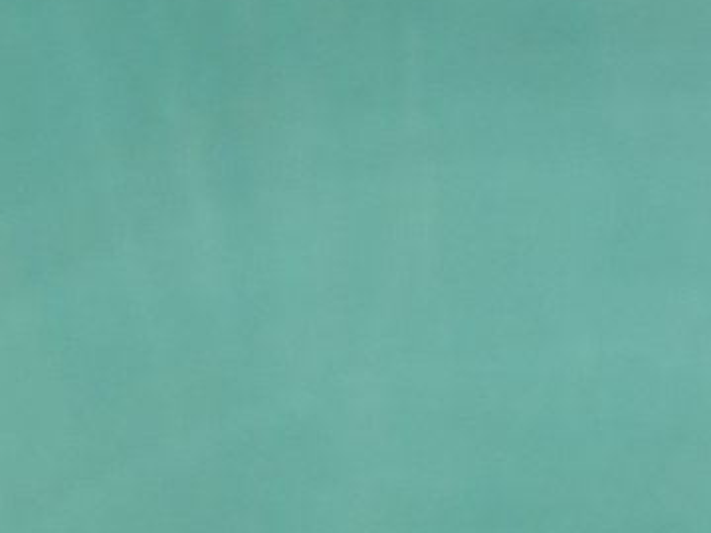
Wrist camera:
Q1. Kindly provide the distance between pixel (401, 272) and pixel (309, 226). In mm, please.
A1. approximately 5mm

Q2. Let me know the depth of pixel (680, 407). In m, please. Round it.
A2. approximately 0.10m

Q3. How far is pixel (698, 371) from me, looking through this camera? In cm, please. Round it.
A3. approximately 9cm

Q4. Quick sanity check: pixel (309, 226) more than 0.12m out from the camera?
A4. no

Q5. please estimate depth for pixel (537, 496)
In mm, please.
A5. approximately 102mm

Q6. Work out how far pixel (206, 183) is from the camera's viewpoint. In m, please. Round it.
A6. approximately 0.08m

